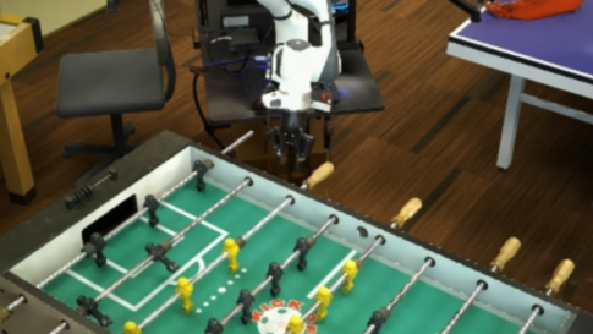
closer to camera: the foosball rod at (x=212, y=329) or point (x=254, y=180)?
the foosball rod at (x=212, y=329)

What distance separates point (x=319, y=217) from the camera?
2.44 meters

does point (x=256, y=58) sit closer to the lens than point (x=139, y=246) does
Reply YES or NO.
NO

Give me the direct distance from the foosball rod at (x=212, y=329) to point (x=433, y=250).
0.61 meters

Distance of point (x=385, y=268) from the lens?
2.36 meters

